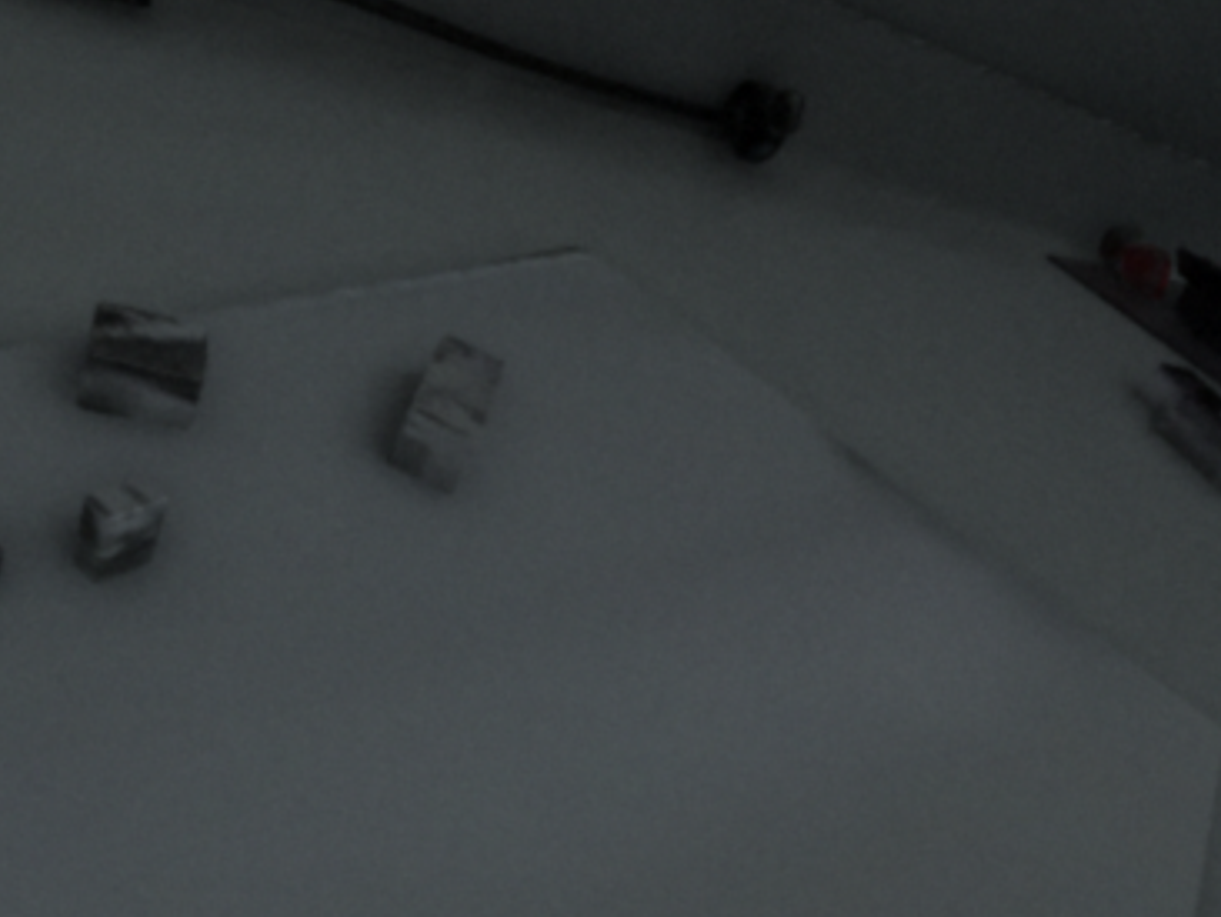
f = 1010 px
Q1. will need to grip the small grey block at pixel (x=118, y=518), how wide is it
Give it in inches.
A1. Around 0.6 in, I'd say.

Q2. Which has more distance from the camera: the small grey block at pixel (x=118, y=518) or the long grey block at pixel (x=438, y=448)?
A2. That's the long grey block.

